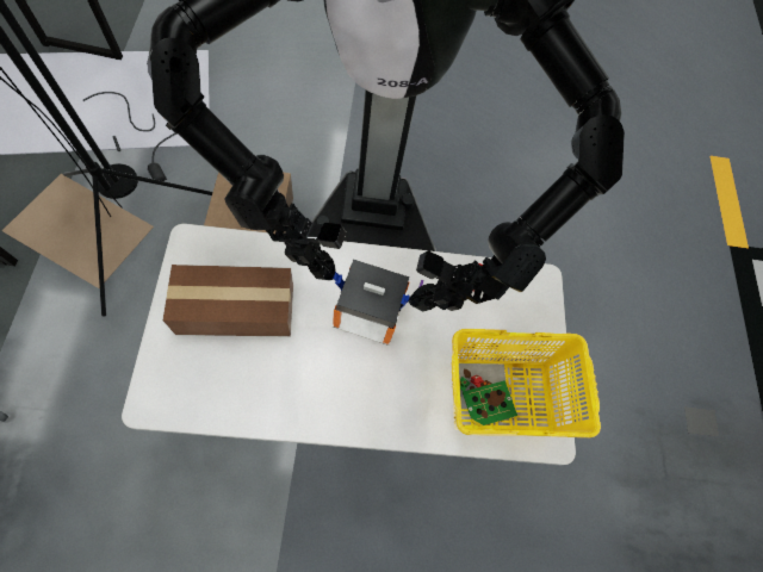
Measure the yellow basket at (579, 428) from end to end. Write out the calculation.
Physical size: about 36.5 cm
Endpoints: (452, 381), (597, 384)
Size in pixels = sqrt((597 - 452)^2 + (384 - 381)^2) = 145 px
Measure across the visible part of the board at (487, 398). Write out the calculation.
Physical size: about 9.6 cm
Endpoints: (484, 386), (494, 421)
Size in pixels = sqrt((494 - 484)^2 + (421 - 386)^2) = 36 px
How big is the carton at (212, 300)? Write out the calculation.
Physical size: about 31.8 cm
Endpoints: (165, 299), (292, 302)
Size in pixels = sqrt((292 - 165)^2 + (302 - 299)^2) = 127 px
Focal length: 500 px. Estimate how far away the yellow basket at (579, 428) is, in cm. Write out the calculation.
Depth = focal length * physical size / size in pixels = 500 * 36.5 / 145 = 125.9 cm
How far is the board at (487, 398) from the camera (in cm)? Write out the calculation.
Depth = focal length * physical size / size in pixels = 500 * 9.6 / 36 = 133.3 cm
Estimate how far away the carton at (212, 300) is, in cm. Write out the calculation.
Depth = focal length * physical size / size in pixels = 500 * 31.8 / 127 = 125.2 cm
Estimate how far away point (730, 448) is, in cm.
210.5
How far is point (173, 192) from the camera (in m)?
2.302
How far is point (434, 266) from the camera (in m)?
1.077
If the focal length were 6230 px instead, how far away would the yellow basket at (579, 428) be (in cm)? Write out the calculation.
Depth = focal length * physical size / size in pixels = 6230 * 36.5 / 145 = 1568.2 cm
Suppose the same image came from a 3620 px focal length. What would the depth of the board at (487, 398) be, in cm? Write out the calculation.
Depth = focal length * physical size / size in pixels = 3620 * 9.6 / 36 = 965.3 cm
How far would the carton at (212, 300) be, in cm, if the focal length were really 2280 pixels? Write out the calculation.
Depth = focal length * physical size / size in pixels = 2280 * 31.8 / 127 = 570.9 cm
